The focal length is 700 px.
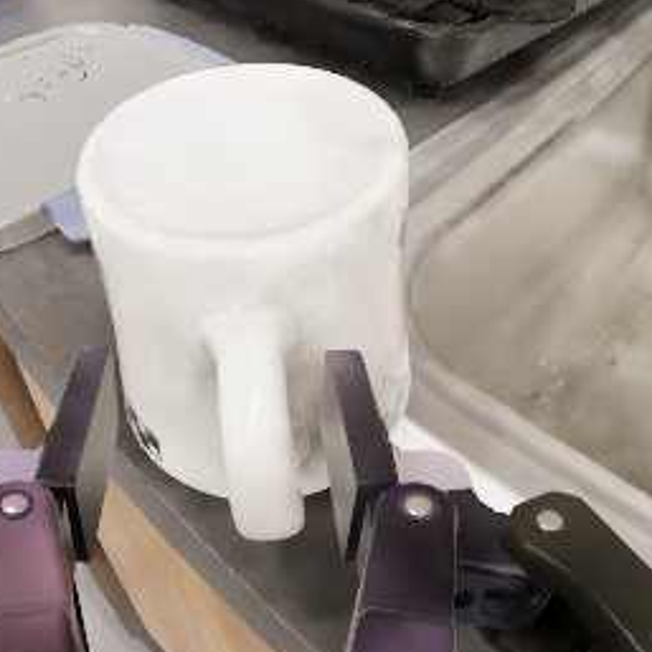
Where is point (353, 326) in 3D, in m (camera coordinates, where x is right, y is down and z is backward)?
(0.006, 0.000, -0.149)

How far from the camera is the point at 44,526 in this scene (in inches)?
3.49

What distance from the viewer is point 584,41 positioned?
1.243 feet

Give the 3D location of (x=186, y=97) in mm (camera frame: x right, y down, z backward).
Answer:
(-34, -56, -163)

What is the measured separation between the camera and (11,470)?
10.2 cm

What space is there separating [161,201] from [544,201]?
9.97 inches

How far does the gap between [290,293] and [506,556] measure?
0.206ft

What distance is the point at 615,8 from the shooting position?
424mm

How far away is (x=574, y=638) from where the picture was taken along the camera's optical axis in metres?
0.100

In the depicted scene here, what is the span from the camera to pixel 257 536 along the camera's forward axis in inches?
5.53

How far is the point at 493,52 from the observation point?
0.325m

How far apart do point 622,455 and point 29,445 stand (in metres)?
0.414

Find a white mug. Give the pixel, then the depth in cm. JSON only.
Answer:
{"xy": [239, 163], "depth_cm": 14.7}

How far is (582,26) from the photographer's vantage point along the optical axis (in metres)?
0.407
